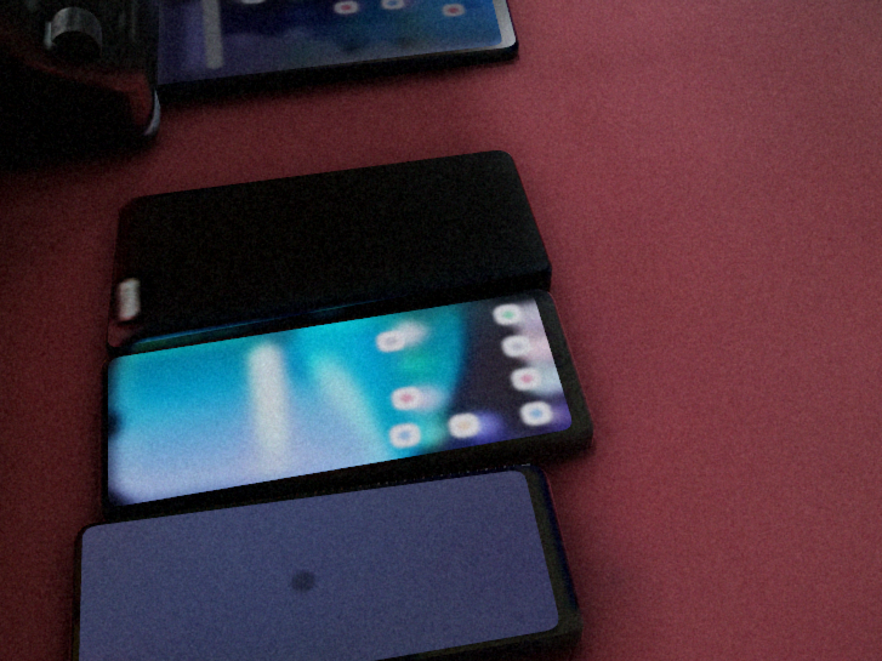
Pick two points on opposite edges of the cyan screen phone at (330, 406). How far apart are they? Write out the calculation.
Real span ≈ 16.5 cm
Opposite edges: (99, 443), (577, 368)
Apparent span = √((577 - 99)² + (443 - 368)²) = 484 px
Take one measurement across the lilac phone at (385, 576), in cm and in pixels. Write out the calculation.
Real span ≈ 15.4 cm
Opposite edges: (70, 633), (565, 545)
Apparent span = √((565 - 70)² + (633 - 545)²) = 503 px
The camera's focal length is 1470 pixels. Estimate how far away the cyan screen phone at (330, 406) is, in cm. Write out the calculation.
Depth = focal length · real span / apparent span = 1470 · 16.5 / 484 = 50.1 cm
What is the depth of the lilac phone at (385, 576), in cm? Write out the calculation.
Depth = focal length · real span / apparent span = 1470 · 15.4 / 503 = 45.0 cm
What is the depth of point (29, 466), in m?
0.51
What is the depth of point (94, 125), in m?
0.61
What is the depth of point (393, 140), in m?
0.62
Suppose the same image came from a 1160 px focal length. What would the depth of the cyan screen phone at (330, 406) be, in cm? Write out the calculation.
Depth = focal length · real span / apparent span = 1160 · 16.5 / 484 = 39.5 cm
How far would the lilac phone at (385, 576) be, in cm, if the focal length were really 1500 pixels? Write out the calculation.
Depth = focal length · real span / apparent span = 1500 · 15.4 / 503 = 45.9 cm
